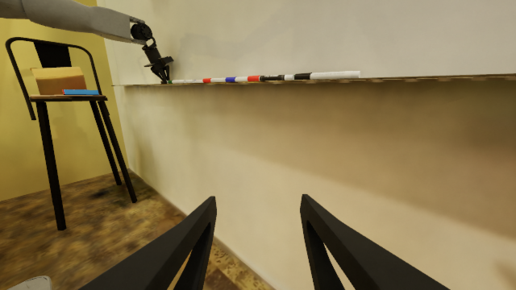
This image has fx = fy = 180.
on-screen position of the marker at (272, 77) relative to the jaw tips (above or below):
above
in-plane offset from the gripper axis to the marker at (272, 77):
3.7 centimetres right and 3.1 centimetres up
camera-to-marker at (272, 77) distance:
46.9 centimetres
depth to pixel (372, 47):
36.8 centimetres
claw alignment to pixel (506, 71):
37.2 centimetres right and 6.1 centimetres up
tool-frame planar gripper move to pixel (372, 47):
23.2 centimetres right and 9.8 centimetres up
